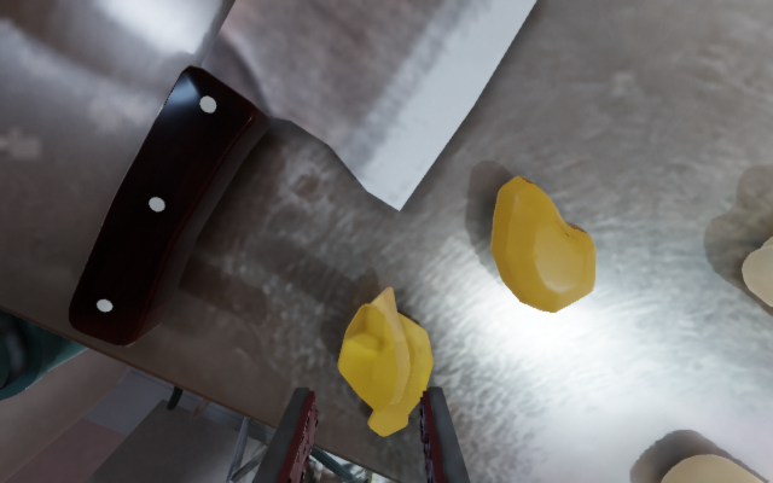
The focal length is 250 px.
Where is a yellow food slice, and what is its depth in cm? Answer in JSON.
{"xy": [375, 374], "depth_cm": 11.9}
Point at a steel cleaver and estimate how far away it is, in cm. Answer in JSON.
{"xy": [437, 65], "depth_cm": 9.5}
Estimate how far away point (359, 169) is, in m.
0.100
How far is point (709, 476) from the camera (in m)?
0.154
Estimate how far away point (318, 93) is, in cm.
9.3
